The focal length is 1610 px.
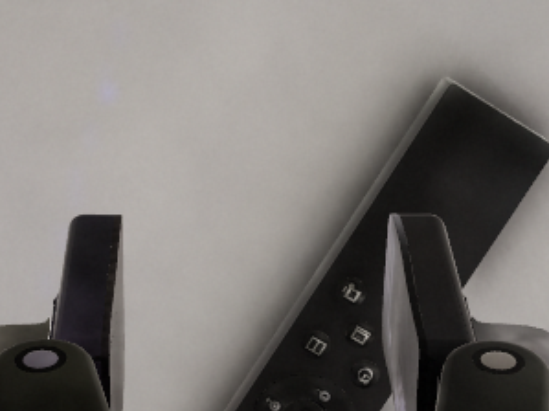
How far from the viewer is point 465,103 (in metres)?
0.482

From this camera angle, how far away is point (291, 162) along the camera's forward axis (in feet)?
1.634

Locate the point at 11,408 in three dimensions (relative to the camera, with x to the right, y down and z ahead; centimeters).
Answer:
(-2.8, 2.2, 17.0)

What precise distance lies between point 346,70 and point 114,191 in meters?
0.080

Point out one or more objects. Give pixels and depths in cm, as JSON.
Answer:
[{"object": "black remote control", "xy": [342, 367], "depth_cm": 49.9}]

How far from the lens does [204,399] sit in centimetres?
51.5

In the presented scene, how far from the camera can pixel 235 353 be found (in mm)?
512

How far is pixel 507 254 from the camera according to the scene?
0.511 m

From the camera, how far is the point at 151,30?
48.5 cm

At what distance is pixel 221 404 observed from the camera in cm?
51.6

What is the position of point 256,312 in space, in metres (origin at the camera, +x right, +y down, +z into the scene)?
(-0.006, 0.034, 0.509)

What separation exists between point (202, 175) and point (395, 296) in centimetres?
28.5

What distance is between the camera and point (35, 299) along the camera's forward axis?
1.650 ft
